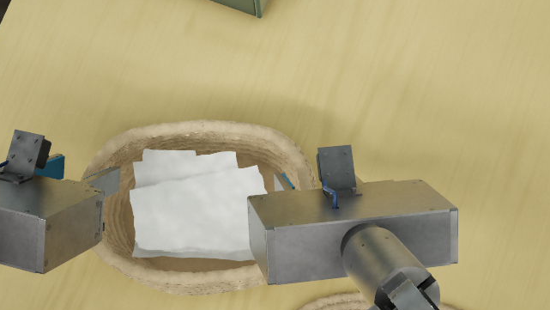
> What's the depth to the spot at (505,202)? Use inches. Just the number.
39
> Please tell me the depth of the white tissues at (177,202) as seen from the camera. Use inches. Just the number.
36
> distance the white tissues at (177,202) and the spot at (489,27)
Use inches. Just the number.
14
